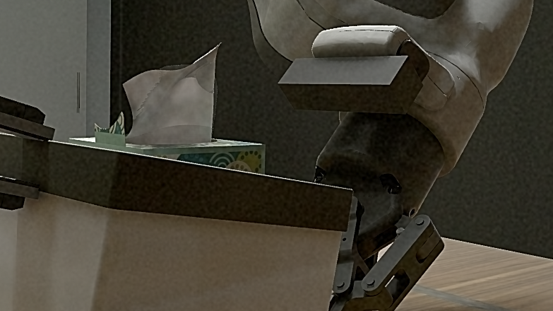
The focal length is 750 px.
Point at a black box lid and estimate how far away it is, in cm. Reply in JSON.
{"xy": [164, 182], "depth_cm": 31.4}
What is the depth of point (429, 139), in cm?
49.0
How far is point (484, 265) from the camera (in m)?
0.74
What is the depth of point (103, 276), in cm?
30.1
